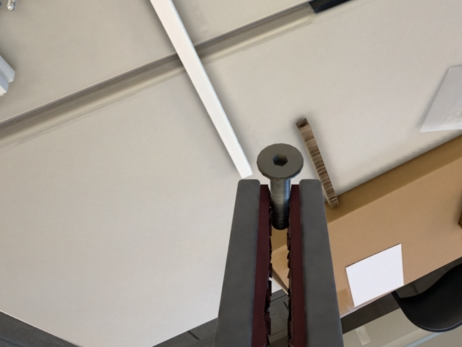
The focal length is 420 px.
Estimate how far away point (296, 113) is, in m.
0.520
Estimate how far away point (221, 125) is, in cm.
46.9
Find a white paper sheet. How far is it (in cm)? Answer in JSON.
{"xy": [387, 274], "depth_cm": 79.3}
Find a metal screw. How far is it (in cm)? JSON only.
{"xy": [280, 168], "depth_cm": 9.1}
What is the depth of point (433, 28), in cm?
50.1
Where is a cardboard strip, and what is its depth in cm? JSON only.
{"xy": [331, 200], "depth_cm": 64.9}
